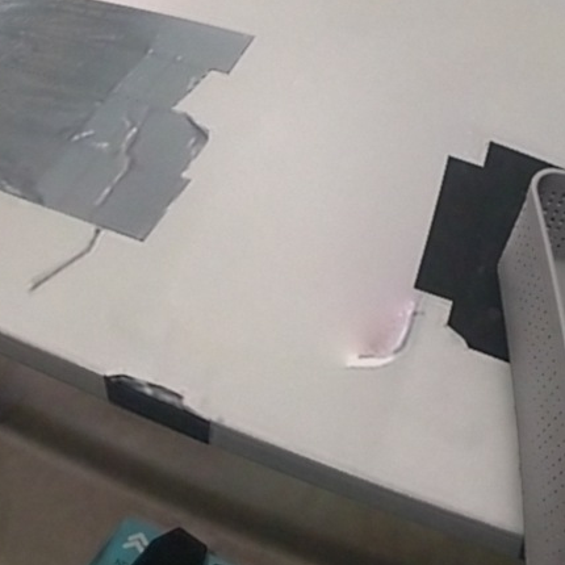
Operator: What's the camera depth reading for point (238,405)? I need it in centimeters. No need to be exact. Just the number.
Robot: 26
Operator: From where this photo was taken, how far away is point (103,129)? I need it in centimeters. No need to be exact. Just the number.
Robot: 34
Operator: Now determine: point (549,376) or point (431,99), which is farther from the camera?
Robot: point (431,99)
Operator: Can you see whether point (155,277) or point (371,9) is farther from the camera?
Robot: point (371,9)
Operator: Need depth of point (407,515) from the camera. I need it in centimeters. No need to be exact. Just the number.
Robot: 26
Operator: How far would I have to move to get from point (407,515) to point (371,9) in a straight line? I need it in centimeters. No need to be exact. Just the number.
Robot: 33
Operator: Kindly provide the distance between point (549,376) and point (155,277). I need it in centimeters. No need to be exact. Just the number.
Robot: 17
